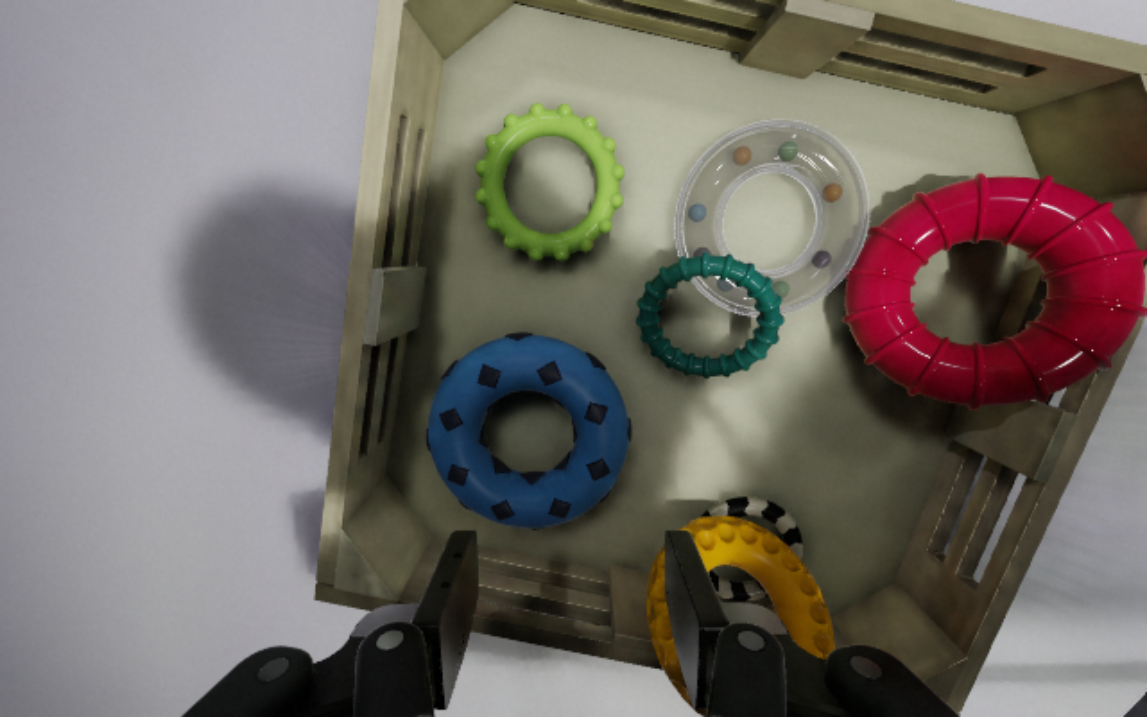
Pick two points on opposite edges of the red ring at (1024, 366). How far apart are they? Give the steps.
True span: about 8.9 cm
Opposite edges: (990, 405), (1000, 175)
Apparent span = sqrt((1000 - 990)^2 + (405 - 175)^2) = 230 px
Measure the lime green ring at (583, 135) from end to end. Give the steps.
True span: about 6.1 cm
Opposite edges: (544, 256), (553, 109)
Apparent span = sqrt((553 - 544)^2 + (256 - 109)^2) = 147 px
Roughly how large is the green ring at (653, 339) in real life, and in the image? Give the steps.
True span: about 6.0 cm
Opposite edges: (636, 321), (779, 308)
Apparent span = sqrt((779 - 636)^2 + (321 - 308)^2) = 144 px
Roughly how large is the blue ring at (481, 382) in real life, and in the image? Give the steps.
True span: about 9.2 cm
Opposite edges: (441, 475), (617, 387)
Apparent span = sqrt((617 - 441)^2 + (475 - 387)^2) = 197 px
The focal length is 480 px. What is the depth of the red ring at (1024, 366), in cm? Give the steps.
Distance from the camera = focal length * true span / apparent span = 480 * 8.9 / 230 = 18.6 cm
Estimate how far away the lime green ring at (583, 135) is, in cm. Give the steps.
Distance from the camera = focal length * true span / apparent span = 480 * 6.1 / 147 = 19.9 cm
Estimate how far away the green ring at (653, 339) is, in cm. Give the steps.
Distance from the camera = focal length * true span / apparent span = 480 * 6.0 / 144 = 20.0 cm
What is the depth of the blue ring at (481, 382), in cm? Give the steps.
Distance from the camera = focal length * true span / apparent span = 480 * 9.2 / 197 = 22.4 cm
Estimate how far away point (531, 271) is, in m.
0.229
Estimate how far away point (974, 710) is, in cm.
28.1
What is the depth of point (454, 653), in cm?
10.8
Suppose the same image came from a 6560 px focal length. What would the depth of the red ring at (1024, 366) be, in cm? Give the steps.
Distance from the camera = focal length * true span / apparent span = 6560 * 8.9 / 230 = 253.8 cm
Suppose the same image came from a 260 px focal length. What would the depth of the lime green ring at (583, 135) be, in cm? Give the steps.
Distance from the camera = focal length * true span / apparent span = 260 * 6.1 / 147 = 10.8 cm
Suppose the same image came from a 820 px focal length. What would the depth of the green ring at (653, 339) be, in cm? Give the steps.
Distance from the camera = focal length * true span / apparent span = 820 * 6.0 / 144 = 34.2 cm
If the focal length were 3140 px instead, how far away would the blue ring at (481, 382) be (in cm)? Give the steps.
Distance from the camera = focal length * true span / apparent span = 3140 * 9.2 / 197 = 146.6 cm
